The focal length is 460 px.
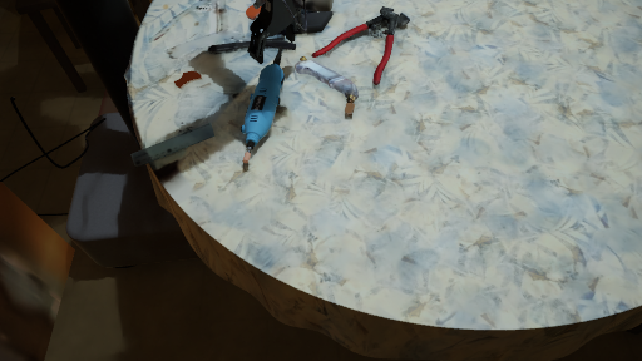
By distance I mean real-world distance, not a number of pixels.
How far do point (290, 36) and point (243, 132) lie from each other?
0.188 metres

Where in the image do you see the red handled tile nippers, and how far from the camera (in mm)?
(385, 18), 898 mm

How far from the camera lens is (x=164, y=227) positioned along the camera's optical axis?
1274mm

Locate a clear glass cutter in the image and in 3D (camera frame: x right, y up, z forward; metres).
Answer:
[319, 69], at (-0.003, 0.200, 0.827)

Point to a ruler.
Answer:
(161, 153)

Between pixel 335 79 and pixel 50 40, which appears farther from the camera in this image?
pixel 50 40

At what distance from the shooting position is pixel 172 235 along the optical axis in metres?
1.292

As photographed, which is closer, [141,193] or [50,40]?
[141,193]

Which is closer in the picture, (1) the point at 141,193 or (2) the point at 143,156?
(2) the point at 143,156

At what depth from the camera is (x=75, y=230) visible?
1.275 meters

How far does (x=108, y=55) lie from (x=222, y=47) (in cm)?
28.7

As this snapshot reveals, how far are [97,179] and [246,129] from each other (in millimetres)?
842

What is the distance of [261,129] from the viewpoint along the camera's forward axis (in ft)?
2.406

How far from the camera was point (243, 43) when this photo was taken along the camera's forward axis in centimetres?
88.3

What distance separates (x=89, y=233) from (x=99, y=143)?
325mm

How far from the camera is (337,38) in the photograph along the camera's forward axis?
88.0 cm

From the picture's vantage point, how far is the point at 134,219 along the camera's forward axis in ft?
4.224

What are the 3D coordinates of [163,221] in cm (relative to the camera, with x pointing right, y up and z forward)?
(-43.9, -11.4, 128.2)

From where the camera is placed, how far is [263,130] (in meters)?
0.738

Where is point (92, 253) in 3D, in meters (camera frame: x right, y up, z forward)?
(-0.666, -0.213, 1.337)
